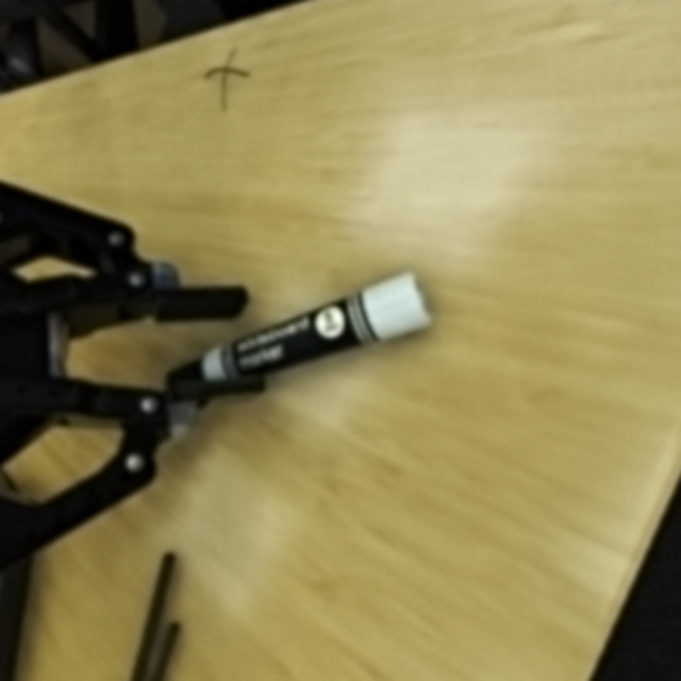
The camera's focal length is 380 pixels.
### Let me know the depth of the spot at column 361, row 218.
(a) 0.048 m (b) 0.090 m (c) 0.312 m (d) 0.167 m
d

### Let me know the depth of the spot at column 390, row 319.
(a) 0.137 m (b) 0.837 m (c) 0.250 m (d) 0.458 m
a

### Let me know the depth of the spot at column 42, row 335.
(a) 0.034 m (b) 0.050 m (c) 0.072 m (d) 0.104 m
d

### Let me know the depth of the spot at column 543, row 466.
(a) 0.205 m (b) 0.132 m
b

### Let me know the depth of the spot at column 145, row 239.
(a) 0.453 m (b) 0.099 m (c) 0.212 m
c

### Let me know the depth of the spot at column 642, row 611.
(a) 0.694 m (b) 0.358 m (c) 0.184 m
a

### So how far away from us is the spot at column 603, row 47 in this picture?
(a) 0.153 m (b) 0.098 m (c) 0.238 m (d) 0.372 m
a

### If I drew a straight line from the spot at column 603, row 47 to the spot at column 361, row 218, how long would it be?
(a) 0.247 m (b) 0.142 m (c) 0.081 m (d) 0.430 m
c

